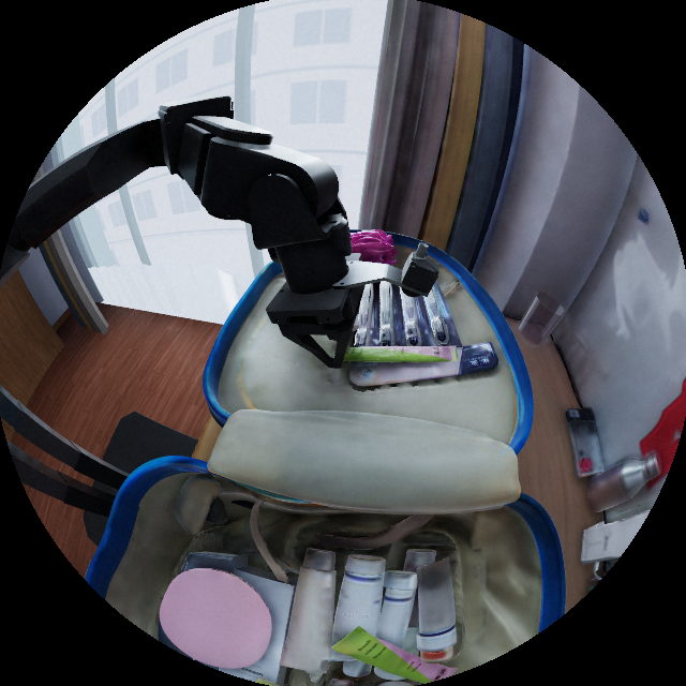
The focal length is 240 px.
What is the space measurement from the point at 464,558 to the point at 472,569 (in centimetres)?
1.6

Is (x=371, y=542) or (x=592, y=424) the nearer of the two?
(x=371, y=542)

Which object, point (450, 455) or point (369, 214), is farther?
point (369, 214)

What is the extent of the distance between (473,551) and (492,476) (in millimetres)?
132

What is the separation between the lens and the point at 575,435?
228mm

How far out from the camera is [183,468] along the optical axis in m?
0.119

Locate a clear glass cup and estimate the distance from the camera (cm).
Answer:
(538, 313), 33.5 cm

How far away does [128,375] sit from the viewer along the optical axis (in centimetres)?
108.2

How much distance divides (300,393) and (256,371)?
4.6 centimetres

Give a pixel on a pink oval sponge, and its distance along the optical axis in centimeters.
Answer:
[224,584], 9.1 centimeters

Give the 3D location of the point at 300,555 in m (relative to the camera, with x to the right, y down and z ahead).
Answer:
(-0.032, 0.159, 0.129)

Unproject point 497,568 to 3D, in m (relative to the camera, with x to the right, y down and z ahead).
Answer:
(0.133, 0.193, 0.110)

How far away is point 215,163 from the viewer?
0.410 feet

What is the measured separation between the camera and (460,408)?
0.643 ft

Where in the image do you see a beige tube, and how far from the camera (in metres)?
(311, 607), 0.090 metres

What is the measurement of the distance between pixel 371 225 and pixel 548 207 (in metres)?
0.388

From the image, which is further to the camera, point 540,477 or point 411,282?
point 540,477

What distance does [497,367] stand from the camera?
223 mm

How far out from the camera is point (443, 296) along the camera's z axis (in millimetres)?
330

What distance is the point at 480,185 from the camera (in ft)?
1.233
